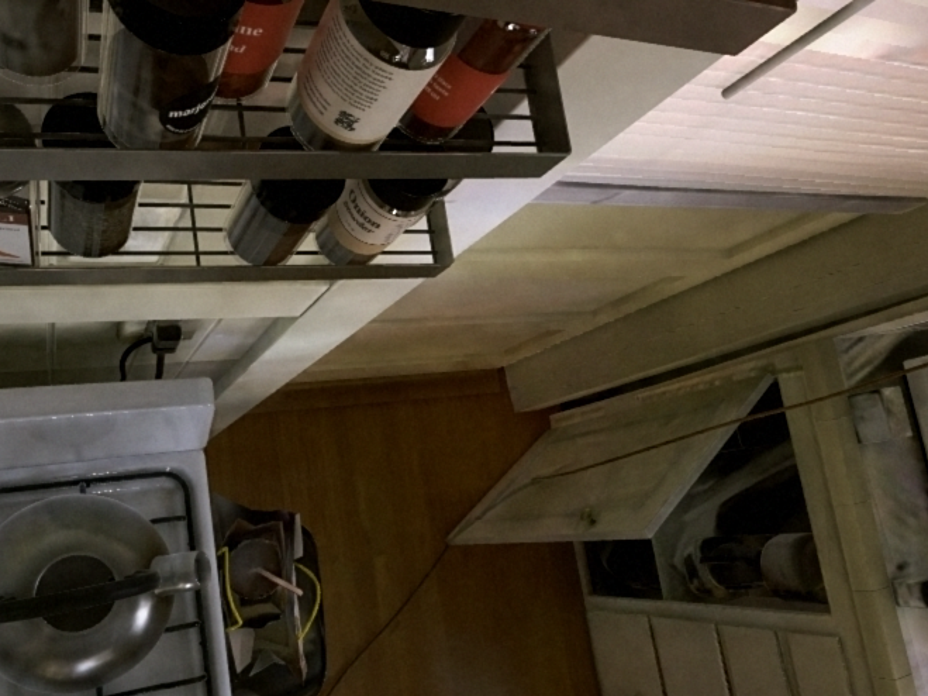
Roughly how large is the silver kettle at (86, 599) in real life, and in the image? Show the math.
Actual span ~ 17.9 cm
Opposite edges: (1, 525), (148, 653)
Apparent span = sqrt((148 - 1)**2 + (653 - 525)**2) = 195 px
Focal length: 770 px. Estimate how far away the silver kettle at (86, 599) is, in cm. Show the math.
Depth = focal length * actual span / apparent span = 770 * 17.9 / 195 = 70.7 cm
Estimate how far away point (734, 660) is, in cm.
166.6
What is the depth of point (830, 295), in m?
1.270
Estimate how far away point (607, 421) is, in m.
1.903
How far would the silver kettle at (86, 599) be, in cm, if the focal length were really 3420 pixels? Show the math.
Depth = focal length * actual span / apparent span = 3420 * 17.9 / 195 = 313.9 cm
